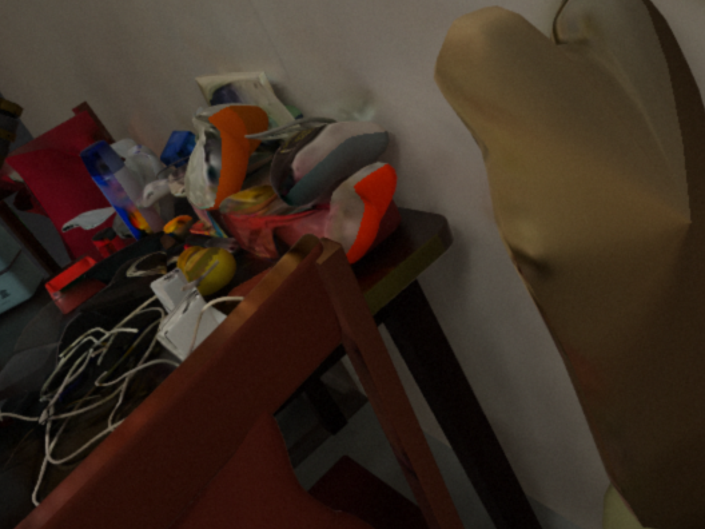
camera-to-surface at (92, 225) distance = 53 inches.
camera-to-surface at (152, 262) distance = 46 inches.
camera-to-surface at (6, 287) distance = 55 inches.
